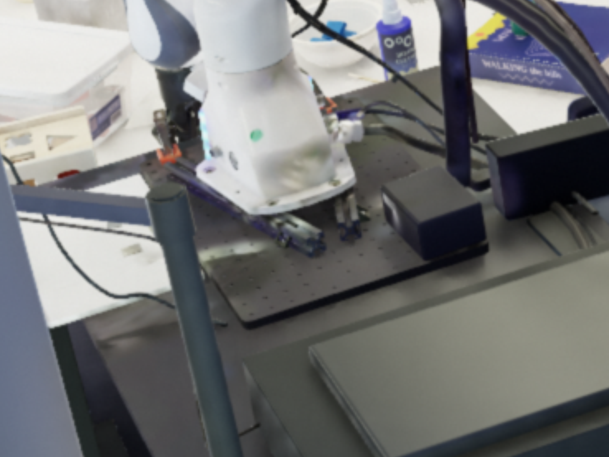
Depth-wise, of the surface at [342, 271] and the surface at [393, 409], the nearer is the surface at [393, 409].
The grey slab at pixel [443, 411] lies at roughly 229cm from the camera.
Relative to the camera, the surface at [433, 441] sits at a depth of 225cm.
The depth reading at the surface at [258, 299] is 272cm.
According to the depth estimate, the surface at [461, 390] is 232cm from the camera.
